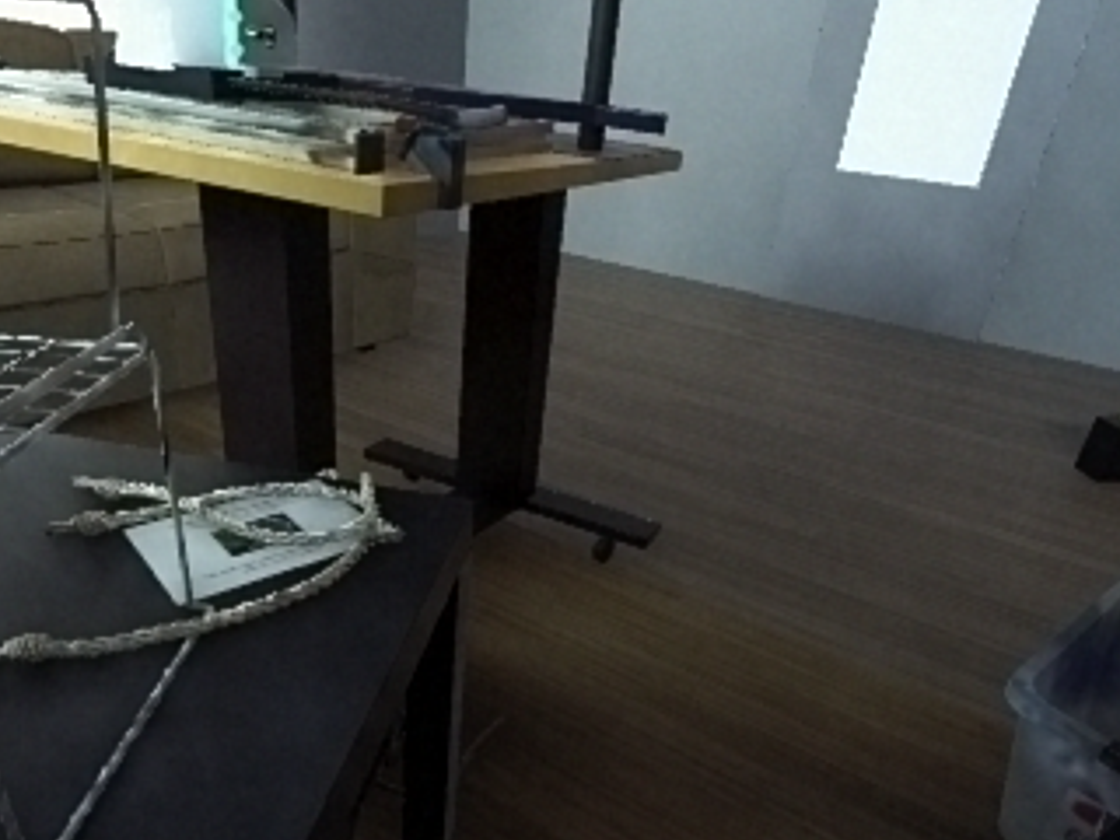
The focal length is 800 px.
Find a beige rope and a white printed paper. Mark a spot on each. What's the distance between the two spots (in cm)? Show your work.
Beige rope: at (295, 491), depth ≈ 73.0 cm
White printed paper: at (211, 544), depth ≈ 65.1 cm
Difference across the image ≈ 6.3 cm
Depth difference = 73.0 − 65.1 = 7.9 cm
Straight-line distance = √(difference across the image² + depth difference²) = √(6.3² + 7.9²) = 10.1 cm
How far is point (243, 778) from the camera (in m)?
0.45
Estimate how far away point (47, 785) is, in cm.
43.4
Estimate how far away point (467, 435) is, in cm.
153.8
